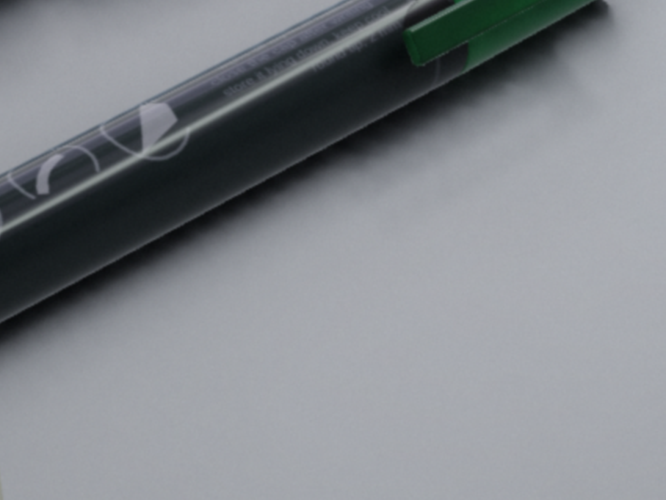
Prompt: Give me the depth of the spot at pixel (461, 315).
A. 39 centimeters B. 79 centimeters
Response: A

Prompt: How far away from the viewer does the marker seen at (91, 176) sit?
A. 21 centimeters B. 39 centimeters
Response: B

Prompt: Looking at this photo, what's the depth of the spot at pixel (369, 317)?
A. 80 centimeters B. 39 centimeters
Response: B

